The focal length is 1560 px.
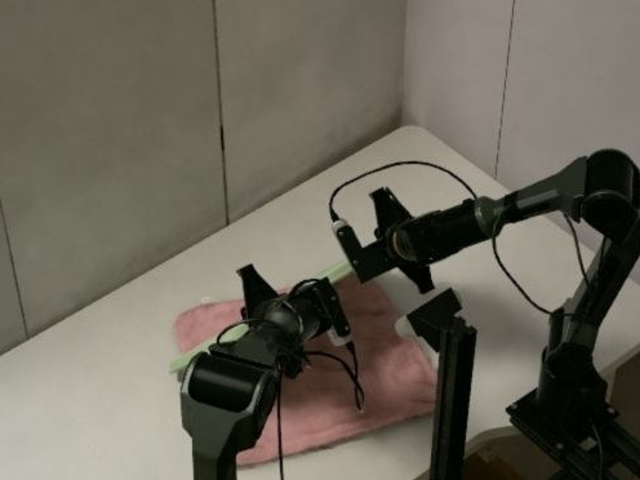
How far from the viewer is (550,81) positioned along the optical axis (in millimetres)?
2492

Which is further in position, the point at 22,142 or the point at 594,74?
the point at 594,74

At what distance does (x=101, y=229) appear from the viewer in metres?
2.43

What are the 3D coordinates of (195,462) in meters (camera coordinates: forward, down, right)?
(1.750, 0.250, -0.140)

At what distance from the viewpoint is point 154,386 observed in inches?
93.59

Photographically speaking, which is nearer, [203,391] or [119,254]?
[203,391]

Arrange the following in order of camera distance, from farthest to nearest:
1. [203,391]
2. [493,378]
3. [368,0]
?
[368,0], [493,378], [203,391]

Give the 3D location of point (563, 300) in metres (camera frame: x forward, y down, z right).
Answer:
(2.504, 0.096, 0.389)

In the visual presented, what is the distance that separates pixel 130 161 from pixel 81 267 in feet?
0.64

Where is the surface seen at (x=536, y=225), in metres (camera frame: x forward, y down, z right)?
(2.627, -0.025, 0.362)

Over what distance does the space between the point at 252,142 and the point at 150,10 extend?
0.40 meters

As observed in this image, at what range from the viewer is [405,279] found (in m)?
2.54

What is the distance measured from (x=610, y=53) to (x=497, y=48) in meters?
0.25

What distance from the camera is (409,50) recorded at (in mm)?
2738

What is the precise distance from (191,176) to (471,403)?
579mm

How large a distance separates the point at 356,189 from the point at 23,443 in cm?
74.5

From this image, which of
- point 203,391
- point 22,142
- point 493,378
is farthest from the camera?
point 493,378

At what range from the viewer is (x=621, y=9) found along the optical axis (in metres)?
2.29

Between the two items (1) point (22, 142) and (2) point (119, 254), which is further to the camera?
(2) point (119, 254)

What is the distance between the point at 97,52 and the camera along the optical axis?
7.274 feet

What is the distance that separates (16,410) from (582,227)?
972mm

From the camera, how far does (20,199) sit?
7.471 ft

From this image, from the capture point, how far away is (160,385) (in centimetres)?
237.9
